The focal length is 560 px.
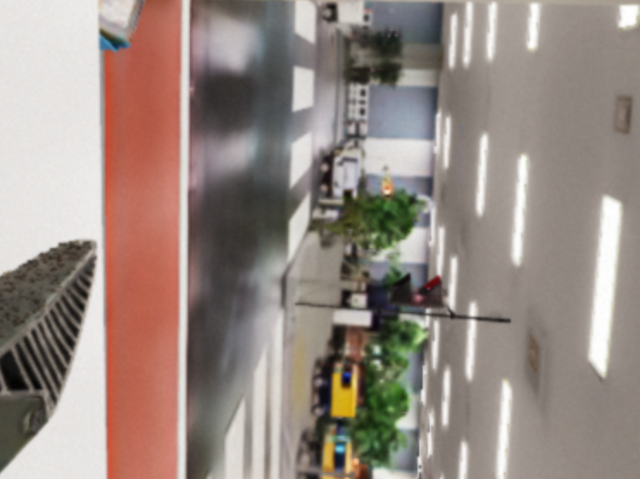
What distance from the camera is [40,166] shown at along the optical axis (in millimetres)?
404

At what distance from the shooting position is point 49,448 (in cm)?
47.3

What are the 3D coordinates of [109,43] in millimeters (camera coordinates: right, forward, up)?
(-742, 1869, 700)

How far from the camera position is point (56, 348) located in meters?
0.147

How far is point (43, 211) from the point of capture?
0.416m

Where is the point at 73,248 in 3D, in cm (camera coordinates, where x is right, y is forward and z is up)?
(-7.5, 17.3, -0.1)

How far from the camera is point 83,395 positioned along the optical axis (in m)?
0.516

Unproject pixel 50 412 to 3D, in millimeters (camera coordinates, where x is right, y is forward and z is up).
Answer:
(-65, 145, -39)

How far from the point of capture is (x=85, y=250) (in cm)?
17.2

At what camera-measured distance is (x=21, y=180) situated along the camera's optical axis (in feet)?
1.263

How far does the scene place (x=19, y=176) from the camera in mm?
383

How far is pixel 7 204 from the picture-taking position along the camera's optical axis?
375 mm
